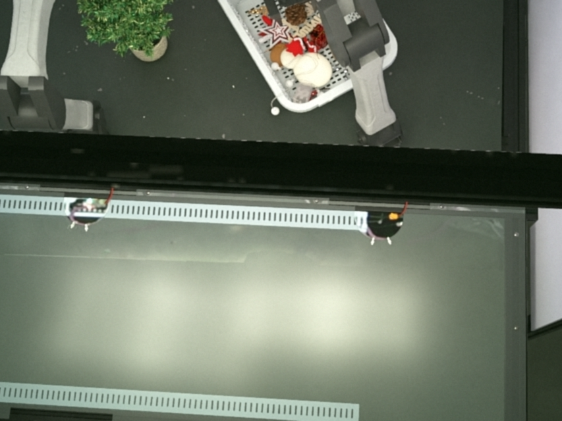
Measured point to point, the snowman ornament at <284, 57> and point <294, 119> are 0.4 ft apart.
The distance between the lens and point <294, 119> is 5.9 ft.
A string stretched from the cream wooden ornament at <311, 27> to point <340, 129> would measure 0.8 ft.
The camera's distance to the snowman ornament at <284, 57> comes out to 5.9 ft.
